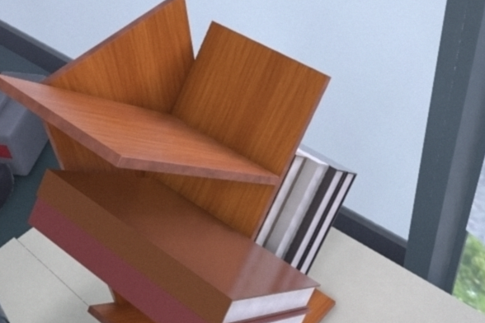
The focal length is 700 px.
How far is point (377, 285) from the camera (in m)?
1.055
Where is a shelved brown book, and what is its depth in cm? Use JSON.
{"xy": [207, 258], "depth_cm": 59.9}
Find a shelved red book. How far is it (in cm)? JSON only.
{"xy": [161, 311], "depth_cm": 56.7}
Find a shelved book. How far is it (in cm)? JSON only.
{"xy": [313, 225], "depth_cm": 78.0}
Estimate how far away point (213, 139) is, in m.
0.740
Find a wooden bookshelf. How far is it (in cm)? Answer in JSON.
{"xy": [169, 110], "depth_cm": 76.9}
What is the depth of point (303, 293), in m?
0.659
